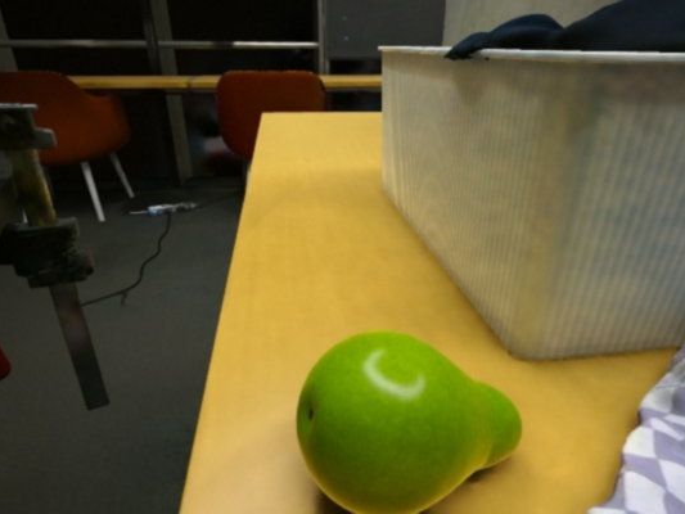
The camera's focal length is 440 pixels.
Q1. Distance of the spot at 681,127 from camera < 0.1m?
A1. Nope.

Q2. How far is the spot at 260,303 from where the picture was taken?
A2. About 0.312m.

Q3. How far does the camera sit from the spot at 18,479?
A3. About 1.031m.

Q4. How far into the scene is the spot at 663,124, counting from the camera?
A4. About 0.195m.

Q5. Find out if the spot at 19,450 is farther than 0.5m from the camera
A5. Yep.

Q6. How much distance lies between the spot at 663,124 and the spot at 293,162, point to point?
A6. About 0.545m.

